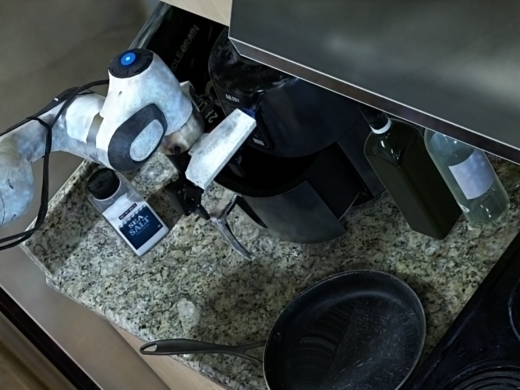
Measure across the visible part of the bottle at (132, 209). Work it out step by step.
Actual size ≈ 7.4 cm
Edges: (112, 227), (145, 199)
Size in the image = sqrt((145 - 112)^2 + (227 - 199)^2) = 43 px
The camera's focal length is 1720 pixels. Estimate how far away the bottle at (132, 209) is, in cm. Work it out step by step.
Distance from the camera = focal length * actual size / size in the image = 1720 * 7.4 / 43 = 296.0 cm
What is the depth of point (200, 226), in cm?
301.2
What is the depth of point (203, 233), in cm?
299.7
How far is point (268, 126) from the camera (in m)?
2.731
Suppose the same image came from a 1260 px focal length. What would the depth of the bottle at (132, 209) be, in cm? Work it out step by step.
Distance from the camera = focal length * actual size / size in the image = 1260 * 7.4 / 43 = 216.8 cm
